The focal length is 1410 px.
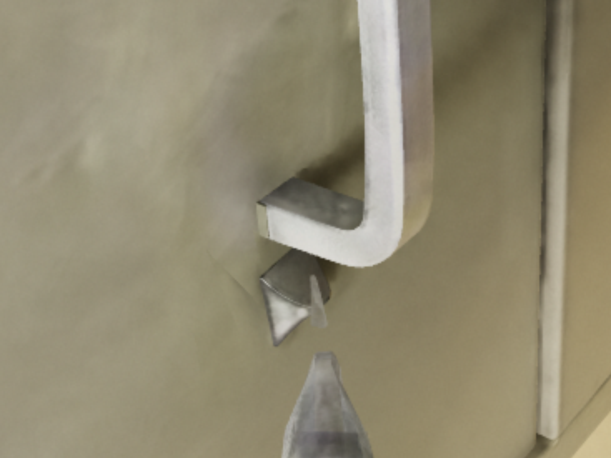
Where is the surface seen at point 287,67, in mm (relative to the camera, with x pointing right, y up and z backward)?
(-3, 27, -239)

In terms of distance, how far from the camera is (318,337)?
10.84 inches

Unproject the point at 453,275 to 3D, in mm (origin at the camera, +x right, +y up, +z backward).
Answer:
(33, -10, -312)

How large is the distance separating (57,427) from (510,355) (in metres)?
0.155

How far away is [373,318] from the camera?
29.0 centimetres

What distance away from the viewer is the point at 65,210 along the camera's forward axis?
0.684ft

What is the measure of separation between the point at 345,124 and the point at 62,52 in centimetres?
7.3

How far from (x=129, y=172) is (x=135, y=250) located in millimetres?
14

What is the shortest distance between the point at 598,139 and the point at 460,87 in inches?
2.67

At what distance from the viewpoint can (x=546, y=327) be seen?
362mm

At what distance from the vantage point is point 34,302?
210 millimetres

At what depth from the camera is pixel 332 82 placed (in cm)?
25.1

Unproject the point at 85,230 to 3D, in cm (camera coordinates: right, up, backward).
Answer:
(-3.2, 0.0, -21.3)

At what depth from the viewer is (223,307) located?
247mm

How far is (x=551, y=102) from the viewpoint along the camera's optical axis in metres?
0.323

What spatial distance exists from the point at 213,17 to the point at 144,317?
1.95 inches

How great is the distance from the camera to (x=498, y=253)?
327mm

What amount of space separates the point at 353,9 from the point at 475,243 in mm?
84
